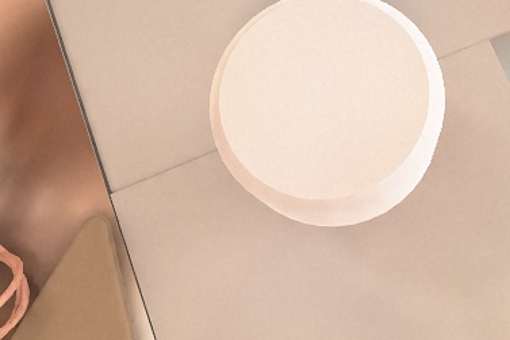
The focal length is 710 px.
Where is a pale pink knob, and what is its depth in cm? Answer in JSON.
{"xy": [294, 104], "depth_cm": 22.3}
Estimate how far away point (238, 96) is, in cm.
22.7
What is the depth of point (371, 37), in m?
0.222
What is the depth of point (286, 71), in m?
0.226
